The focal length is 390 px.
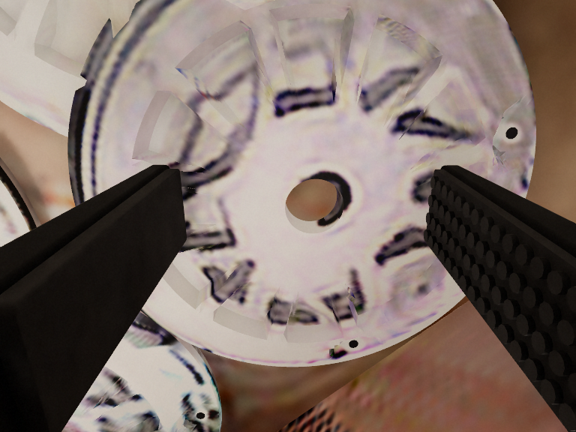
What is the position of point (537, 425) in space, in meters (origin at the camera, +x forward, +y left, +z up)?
(0.097, -0.063, -0.053)

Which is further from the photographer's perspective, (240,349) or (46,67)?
(240,349)

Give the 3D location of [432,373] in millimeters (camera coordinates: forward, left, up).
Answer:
(133, -50, -54)

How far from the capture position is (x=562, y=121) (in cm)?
12.3

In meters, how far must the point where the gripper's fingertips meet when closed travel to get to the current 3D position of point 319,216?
0.03

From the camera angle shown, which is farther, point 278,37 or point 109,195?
point 278,37

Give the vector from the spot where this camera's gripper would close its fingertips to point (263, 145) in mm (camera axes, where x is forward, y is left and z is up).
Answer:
(-9, 11, 13)

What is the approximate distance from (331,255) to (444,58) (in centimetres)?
6.1

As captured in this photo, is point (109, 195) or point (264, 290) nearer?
point (109, 195)

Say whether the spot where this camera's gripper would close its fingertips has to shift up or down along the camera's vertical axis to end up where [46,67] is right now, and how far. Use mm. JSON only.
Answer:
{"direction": "up", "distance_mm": 32}

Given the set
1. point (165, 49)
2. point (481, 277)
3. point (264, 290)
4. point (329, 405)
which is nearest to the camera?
point (481, 277)

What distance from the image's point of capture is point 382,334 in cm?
13.4

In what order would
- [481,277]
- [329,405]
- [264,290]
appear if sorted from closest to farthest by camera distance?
[481,277]
[264,290]
[329,405]

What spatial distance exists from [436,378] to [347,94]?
0.10m

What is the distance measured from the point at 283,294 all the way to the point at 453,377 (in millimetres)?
62

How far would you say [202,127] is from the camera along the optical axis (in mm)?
102

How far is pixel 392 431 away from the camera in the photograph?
0.416 ft

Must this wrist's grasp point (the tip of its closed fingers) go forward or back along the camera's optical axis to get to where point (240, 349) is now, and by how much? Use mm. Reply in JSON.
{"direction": "forward", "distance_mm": 25}

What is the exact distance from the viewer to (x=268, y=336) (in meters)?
0.13

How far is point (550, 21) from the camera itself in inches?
4.43

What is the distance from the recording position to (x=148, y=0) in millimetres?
93

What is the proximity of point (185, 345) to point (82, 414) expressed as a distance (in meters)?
0.04

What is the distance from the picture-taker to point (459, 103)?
0.11 m

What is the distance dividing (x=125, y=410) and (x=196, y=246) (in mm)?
80

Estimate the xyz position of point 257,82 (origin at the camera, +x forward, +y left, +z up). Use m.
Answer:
(0.098, 0.008, 0.034)

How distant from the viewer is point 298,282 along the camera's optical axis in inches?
4.66

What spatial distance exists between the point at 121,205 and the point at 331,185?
7.5cm
